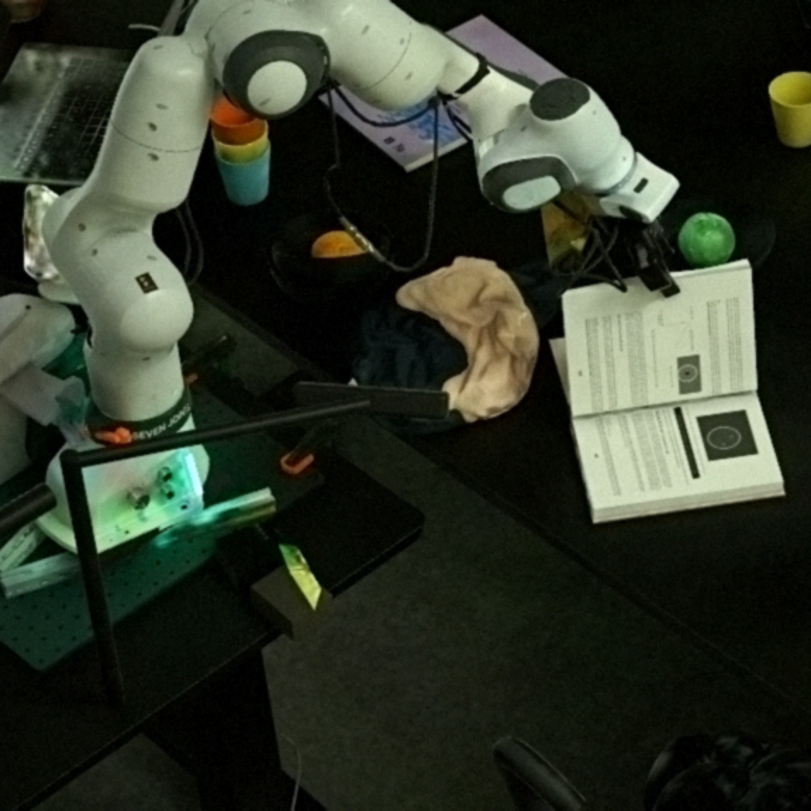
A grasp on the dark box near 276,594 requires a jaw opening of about 8 centimetres.
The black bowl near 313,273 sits 470 centimetres from the camera.
